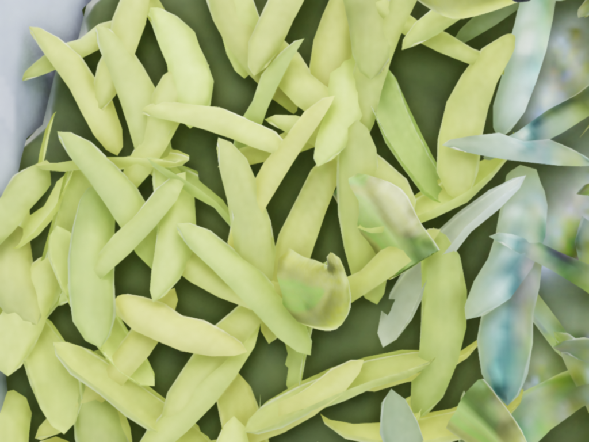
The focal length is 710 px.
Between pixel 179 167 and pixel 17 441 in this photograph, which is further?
pixel 179 167

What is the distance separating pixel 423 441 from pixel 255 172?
0.085 m

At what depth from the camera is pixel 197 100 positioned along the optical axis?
0.201 meters

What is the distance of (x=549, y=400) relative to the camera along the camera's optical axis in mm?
166

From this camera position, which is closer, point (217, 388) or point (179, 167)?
point (217, 388)

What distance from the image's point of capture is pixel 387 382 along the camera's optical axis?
172mm

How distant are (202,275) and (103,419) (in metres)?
0.044

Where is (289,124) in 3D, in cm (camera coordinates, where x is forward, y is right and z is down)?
(19.2, -0.1, -2.6)

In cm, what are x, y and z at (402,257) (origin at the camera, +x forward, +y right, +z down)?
(17.3, 2.6, 0.9)

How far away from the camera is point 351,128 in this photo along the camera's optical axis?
0.184 metres

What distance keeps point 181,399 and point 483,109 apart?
10.7 centimetres

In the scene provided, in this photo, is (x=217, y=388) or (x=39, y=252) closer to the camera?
(x=217, y=388)

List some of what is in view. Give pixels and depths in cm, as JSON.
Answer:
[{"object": "green pod", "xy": [400, 229], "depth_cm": 17.3}]

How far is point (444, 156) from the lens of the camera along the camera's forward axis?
18.2cm

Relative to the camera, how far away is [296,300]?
0.175 m

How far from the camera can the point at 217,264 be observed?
0.182 m

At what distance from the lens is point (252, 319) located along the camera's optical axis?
0.182m

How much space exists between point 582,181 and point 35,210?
0.154m
